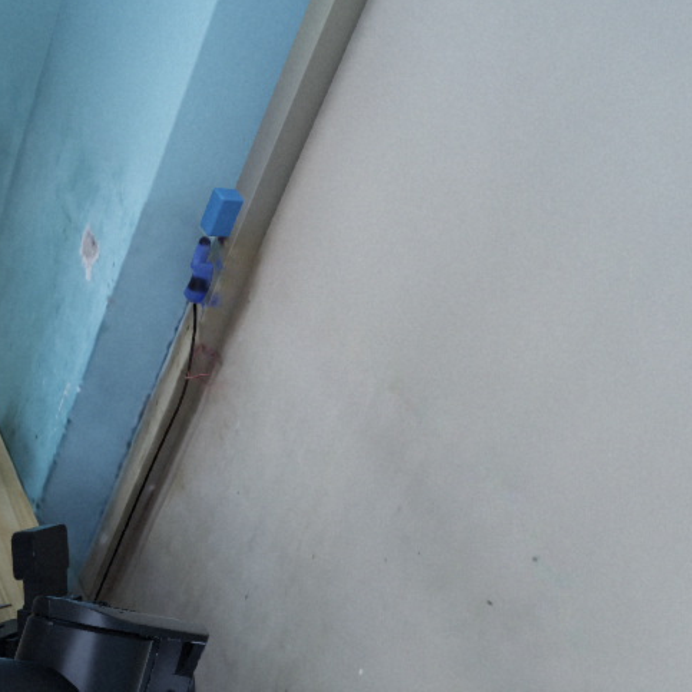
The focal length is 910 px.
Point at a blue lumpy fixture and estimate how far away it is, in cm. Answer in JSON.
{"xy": [194, 288], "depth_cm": 112.7}
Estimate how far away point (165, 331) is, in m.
1.207
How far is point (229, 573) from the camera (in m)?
1.198
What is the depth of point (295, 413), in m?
1.098
